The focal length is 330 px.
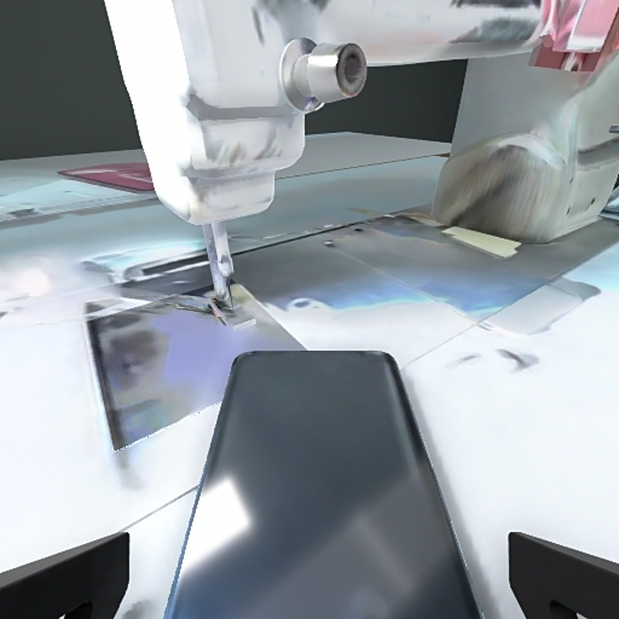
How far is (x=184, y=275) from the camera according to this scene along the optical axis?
24.4 cm

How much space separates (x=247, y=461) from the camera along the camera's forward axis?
108 millimetres

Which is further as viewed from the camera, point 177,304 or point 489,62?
point 489,62

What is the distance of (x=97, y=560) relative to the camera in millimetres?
72

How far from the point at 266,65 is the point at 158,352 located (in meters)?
0.136

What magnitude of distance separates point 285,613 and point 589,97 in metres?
0.345

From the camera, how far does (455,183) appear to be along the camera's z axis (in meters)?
0.307

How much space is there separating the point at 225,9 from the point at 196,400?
0.455 ft

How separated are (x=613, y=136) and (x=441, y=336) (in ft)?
0.878

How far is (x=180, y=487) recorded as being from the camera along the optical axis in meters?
0.112

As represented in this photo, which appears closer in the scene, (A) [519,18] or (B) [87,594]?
(B) [87,594]

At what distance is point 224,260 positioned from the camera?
0.176 m

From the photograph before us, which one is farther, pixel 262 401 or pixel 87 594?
pixel 262 401

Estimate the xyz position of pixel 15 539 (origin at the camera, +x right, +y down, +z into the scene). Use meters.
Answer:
(-0.089, 0.069, 0.099)

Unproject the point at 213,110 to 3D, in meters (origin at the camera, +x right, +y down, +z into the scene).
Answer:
(-0.031, -0.065, 0.107)

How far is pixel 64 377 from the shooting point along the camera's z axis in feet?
0.512

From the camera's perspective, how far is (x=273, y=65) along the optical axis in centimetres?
11.1

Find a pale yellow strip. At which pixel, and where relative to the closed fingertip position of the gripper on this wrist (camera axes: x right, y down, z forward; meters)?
(495,247), offset (0.154, -0.117, 0.190)
